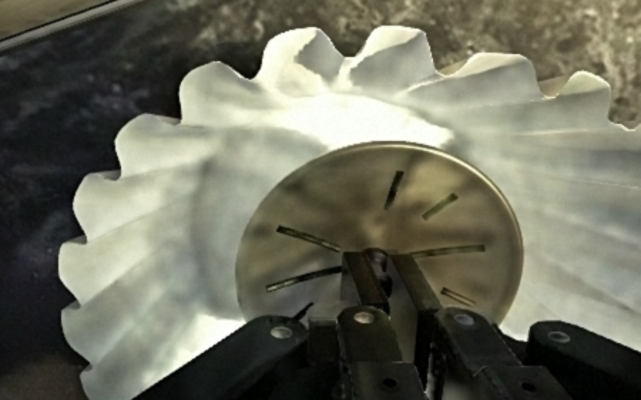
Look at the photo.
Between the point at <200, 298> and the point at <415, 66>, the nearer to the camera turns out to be the point at <415, 66>.
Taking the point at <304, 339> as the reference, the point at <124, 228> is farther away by two inches.
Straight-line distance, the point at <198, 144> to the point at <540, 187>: four inches.
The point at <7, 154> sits eight inches from the camera.
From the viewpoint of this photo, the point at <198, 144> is seven inches away.
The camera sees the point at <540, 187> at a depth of eight inches.
